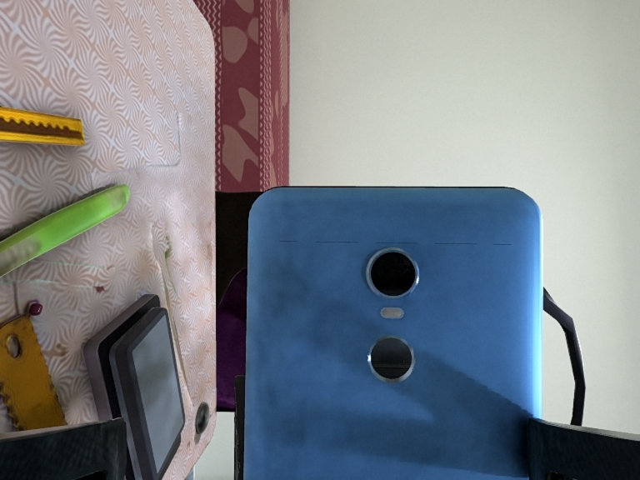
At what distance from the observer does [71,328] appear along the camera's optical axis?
201 millimetres

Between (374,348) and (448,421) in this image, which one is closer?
(448,421)

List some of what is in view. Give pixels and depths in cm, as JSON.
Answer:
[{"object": "grey phone", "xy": [157, 377], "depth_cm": 24.4}, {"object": "yellow box cutter", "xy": [43, 126], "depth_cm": 17.2}, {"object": "green toothbrush", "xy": [18, 247], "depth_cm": 15.6}, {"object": "blue slab", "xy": [326, 242], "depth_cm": 9.1}]

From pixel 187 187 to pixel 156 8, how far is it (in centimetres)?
14.3

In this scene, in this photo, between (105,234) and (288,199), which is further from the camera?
(105,234)

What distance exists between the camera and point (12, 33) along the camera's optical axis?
0.542 ft

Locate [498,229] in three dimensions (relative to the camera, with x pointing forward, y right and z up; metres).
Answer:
(0.088, 0.043, 0.002)

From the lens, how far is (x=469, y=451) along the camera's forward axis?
0.09 m

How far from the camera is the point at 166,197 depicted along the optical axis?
30.4 centimetres

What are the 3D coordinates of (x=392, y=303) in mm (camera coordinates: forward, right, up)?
(89, 18, -15)

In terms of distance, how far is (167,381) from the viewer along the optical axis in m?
0.26

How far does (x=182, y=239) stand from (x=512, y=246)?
0.30 meters

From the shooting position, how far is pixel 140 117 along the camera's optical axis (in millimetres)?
266

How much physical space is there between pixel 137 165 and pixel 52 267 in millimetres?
102

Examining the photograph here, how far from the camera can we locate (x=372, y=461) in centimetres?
8.9

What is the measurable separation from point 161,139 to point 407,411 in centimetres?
28.3

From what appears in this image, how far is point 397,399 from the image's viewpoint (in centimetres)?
8.9

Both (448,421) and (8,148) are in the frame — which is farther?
(8,148)
